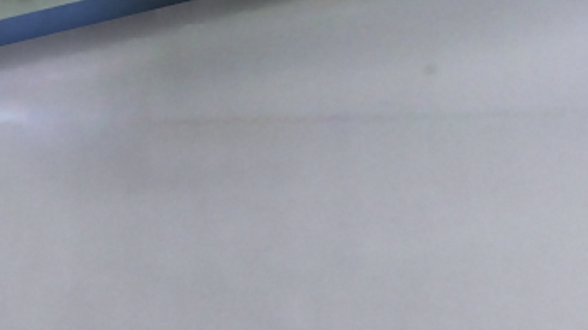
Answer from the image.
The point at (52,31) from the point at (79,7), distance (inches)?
0.3 inches

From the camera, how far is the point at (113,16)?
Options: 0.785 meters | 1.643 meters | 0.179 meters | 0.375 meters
0.179 meters

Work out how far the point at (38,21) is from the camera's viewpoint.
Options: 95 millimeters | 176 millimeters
176 millimeters

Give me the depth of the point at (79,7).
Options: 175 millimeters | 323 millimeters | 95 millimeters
175 millimeters

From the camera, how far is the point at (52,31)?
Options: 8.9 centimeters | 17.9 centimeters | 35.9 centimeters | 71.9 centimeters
17.9 centimeters

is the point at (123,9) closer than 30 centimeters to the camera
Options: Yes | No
Yes

